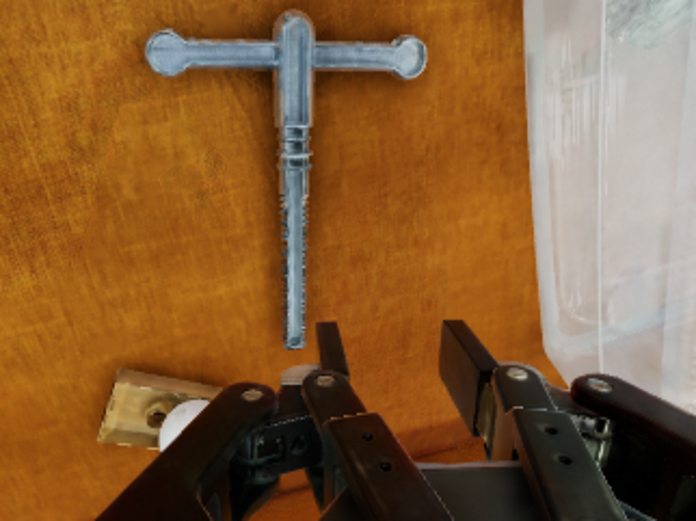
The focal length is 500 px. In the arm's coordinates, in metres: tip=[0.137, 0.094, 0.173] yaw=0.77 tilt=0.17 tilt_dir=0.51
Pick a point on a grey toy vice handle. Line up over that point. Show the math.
Grey toy vice handle: at (165, 46)
Spot straight below the gripper: (326, 264)
Gap right in the image ~ -0.069 m
Gap up in the image ~ 0.099 m
Image right, in the arm's axes = (cos(yaw), sin(yaw)) = (cos(0.77), sin(0.77)) = (0.718, 0.696)
Image up, in the arm's axes = (-sin(yaw), cos(yaw)) = (-0.696, 0.718)
Move = gap right * image right + gap up * image up = -0.069 * (0.718, 0.696) + 0.099 * (-0.696, 0.718) = (-0.118, 0.023) m
New position = tip + move = (0.137, 0.094) + (-0.118, 0.023) = (0.019, 0.117) m
Distance to move = sqrt((-0.118)**2 + 0.023**2) = 0.120 m
Already lined up (within 0.02 m)? 0.120 >= 0.02, so no
